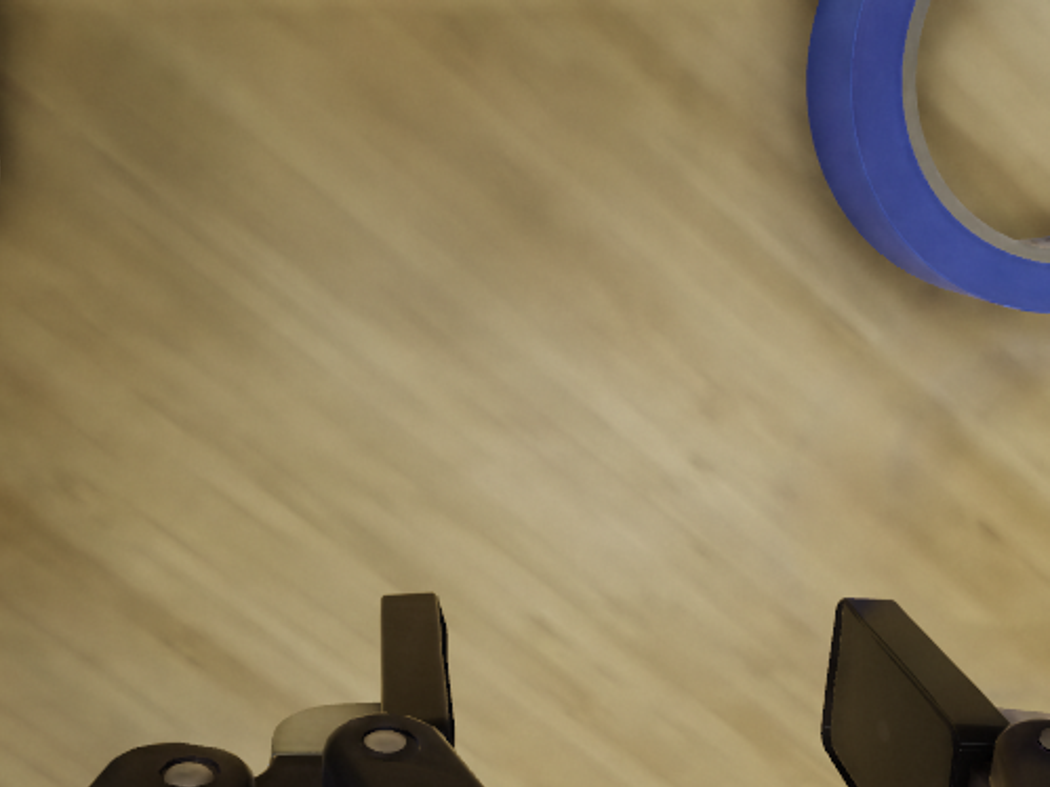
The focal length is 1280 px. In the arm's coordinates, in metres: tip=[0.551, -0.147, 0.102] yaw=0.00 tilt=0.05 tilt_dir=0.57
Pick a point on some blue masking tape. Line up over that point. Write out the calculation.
Blue masking tape: pixel (924, 226)
Going straight down, the gripper lands at: (500, 420)
Offset right in the image ≈ 0.082 m
Offset up in the image ≈ 0.046 m
Image right, in the arm's axes = (cos(yaw), sin(yaw)) = (cos(0.00), sin(0.00)) = (1.000, 0.000)
Image up, in the arm's axes = (-sin(yaw), cos(yaw)) = (0.000, 1.000)
Move = offset right × image right + offset up × image up = 0.082 × (1.000, 0.000) + 0.046 × (0.000, 1.000) = (0.082, 0.046) m
Target = tip + move = (0.551, -0.147) + (0.082, 0.046) = (0.633, -0.101) m
Length of the move = √(0.082² + 0.046²) = 0.094 m
Already lined up (within 0.02 m)? 0.094 ≥ 0.02, so no
